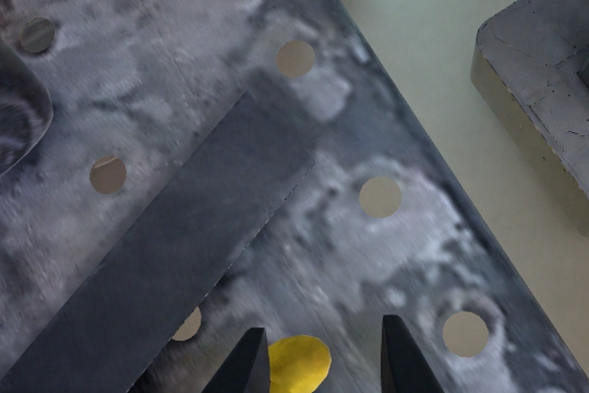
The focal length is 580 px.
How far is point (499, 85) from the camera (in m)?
1.184
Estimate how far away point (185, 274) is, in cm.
16.2
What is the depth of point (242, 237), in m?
0.164
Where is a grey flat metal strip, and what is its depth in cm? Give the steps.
Position in the image: (141, 275)
Opposite edges: (121, 238), (199, 303)
Size in pixels = sqrt((199 - 121)^2 + (303 - 238)^2) = 102 px
Physical size ≈ 3.0 cm
Distance from the camera = focal length * physical size / size in pixels = 580 * 3.0 / 102 = 17.1 cm
